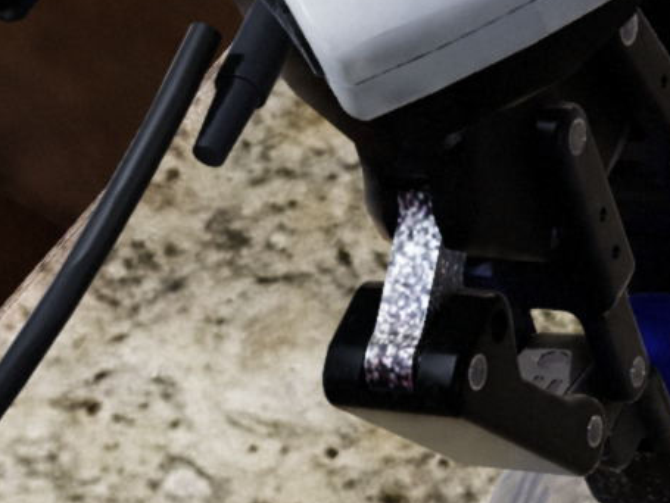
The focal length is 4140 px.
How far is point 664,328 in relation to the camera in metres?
0.785

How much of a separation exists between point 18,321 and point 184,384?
54 mm

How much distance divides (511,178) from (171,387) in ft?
1.581

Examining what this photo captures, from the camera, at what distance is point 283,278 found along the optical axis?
120.0cm

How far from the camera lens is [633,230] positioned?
2.568 feet

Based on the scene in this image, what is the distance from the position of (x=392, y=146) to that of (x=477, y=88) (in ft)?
0.071

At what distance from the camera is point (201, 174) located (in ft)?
4.012

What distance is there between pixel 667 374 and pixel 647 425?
17 millimetres

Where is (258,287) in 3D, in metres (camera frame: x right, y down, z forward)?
(-0.022, 0.010, 1.199)

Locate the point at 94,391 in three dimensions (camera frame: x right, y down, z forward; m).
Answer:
(-0.068, 0.040, 1.182)

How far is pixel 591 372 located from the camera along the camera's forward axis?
2.444ft

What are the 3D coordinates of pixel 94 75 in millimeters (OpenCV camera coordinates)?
(-114, -84, 1970)

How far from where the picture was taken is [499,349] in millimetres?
703

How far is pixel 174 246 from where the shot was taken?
1.209 metres

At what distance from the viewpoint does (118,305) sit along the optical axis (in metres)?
1.199

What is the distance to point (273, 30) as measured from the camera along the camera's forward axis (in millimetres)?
653
